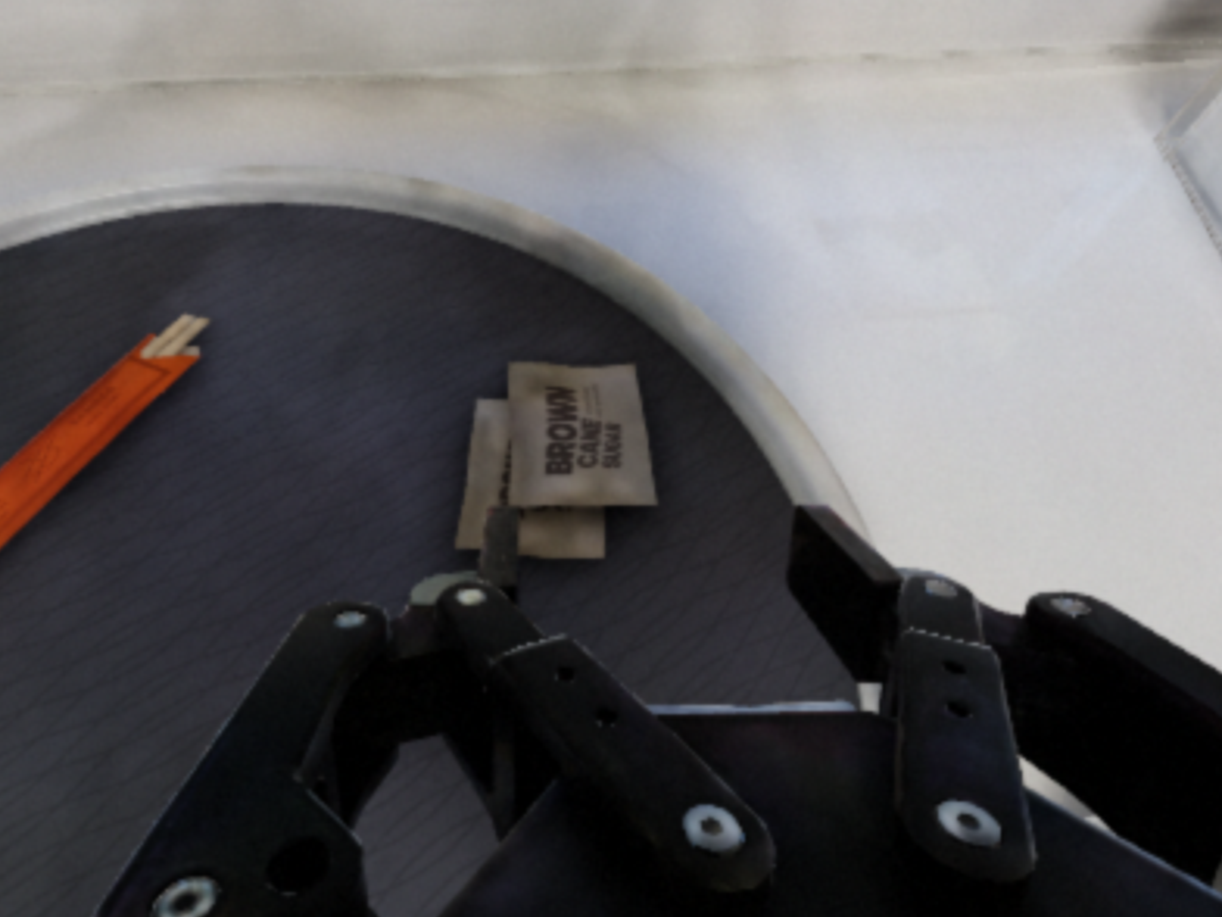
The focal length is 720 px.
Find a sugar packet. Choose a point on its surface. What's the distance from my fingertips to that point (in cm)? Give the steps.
Where the fingertips would meet: at (655, 538), depth ≈ 17.1 cm
Sugar packet: at (587, 431), depth ≈ 25.5 cm
Forward = object depth - fingertip depth = 25.5 - 17.1 = 8.4 cm
Right of the fingertips ≈ -1.1 cm
Down from the fingertips ≈ -2.6 cm
Straight-line distance = sqrt(forward^2 + right^2 + down^2) = sqrt(8.4^2 + (-1.1)^2 + (-2.6)^2) = 8.9 cm
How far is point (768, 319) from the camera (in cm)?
32.7
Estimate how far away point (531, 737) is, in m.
0.095
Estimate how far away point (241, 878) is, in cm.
6.8
